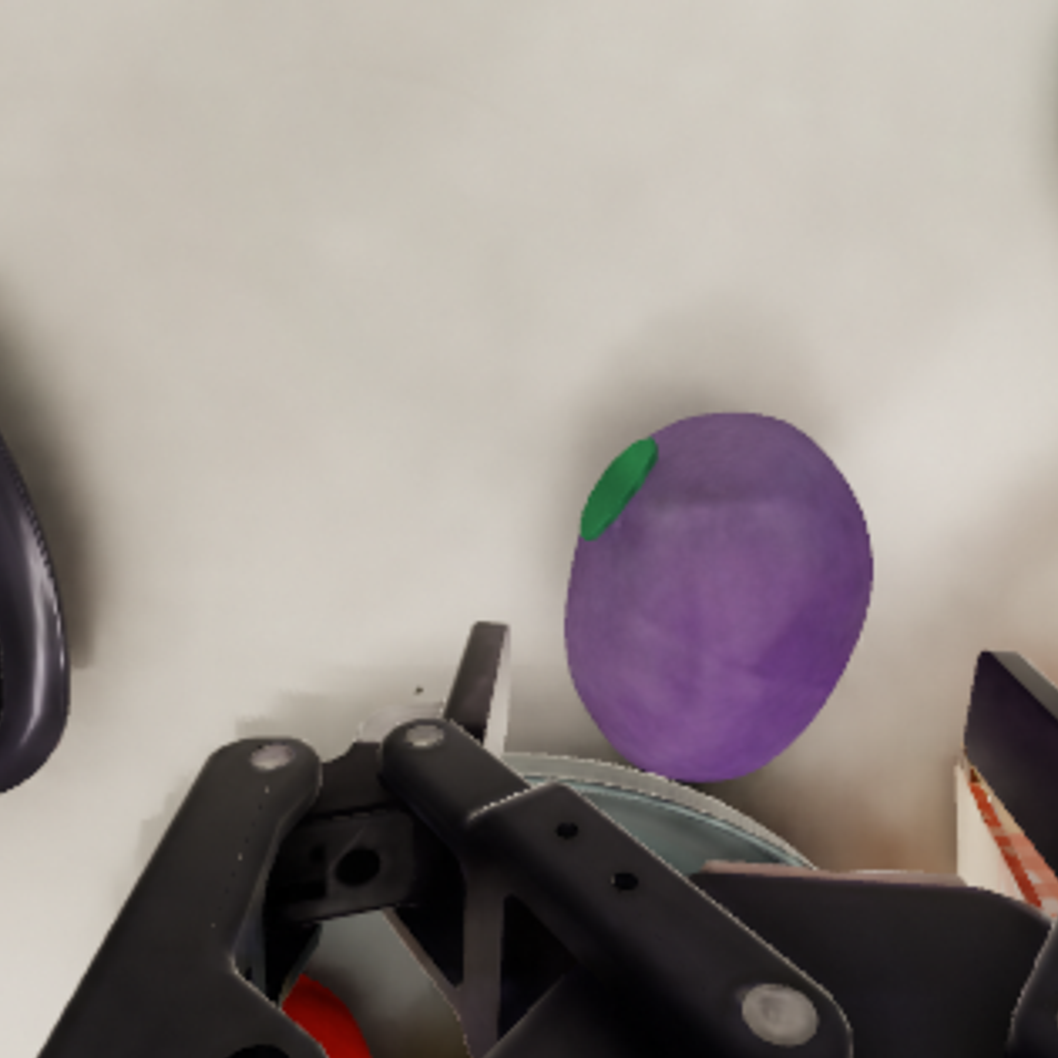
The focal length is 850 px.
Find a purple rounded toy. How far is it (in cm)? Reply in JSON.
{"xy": [740, 562], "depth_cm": 16.6}
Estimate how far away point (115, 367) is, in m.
0.22
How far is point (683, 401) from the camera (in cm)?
22.2
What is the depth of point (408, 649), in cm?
24.1
